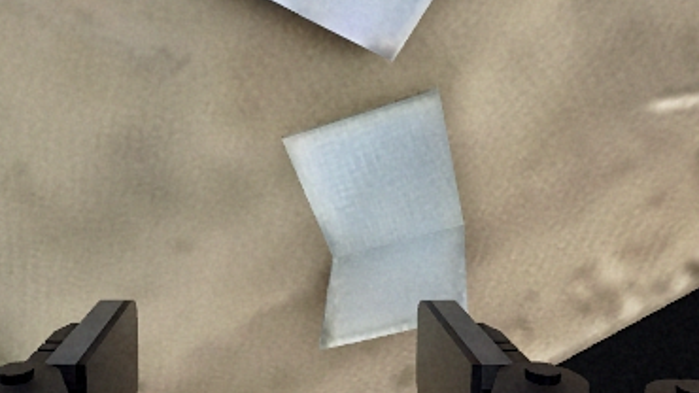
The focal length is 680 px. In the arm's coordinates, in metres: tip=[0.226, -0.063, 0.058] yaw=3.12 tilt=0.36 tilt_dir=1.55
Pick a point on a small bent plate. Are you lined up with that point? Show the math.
Small bent plate: at (414, 223)
Where the gripper would land: (276, 226)
Gap right in the image ≈ 0.036 m
Gap up in the image ≈ 0.002 m
Image right, in the arm's axes = (cos(yaw), sin(yaw)) = (cos(3.12), sin(3.12)) = (-1.000, 0.022)
Image up, in the arm's axes = (-sin(yaw), cos(yaw)) = (-0.022, -1.000)
Move = gap right × image right + gap up × image up = 0.036 × (-1.000, 0.022) + 0.002 × (-0.022, -1.000) = (-0.036, -0.001) m
Goal = tip + move = (0.226, -0.063) + (-0.036, -0.001) = (0.190, -0.064) m
Length of the move = √((-0.036)² + (-0.001)²) = 0.036 m
Lined up (within 0.02 m)? 0.036 ≥ 0.02, so no
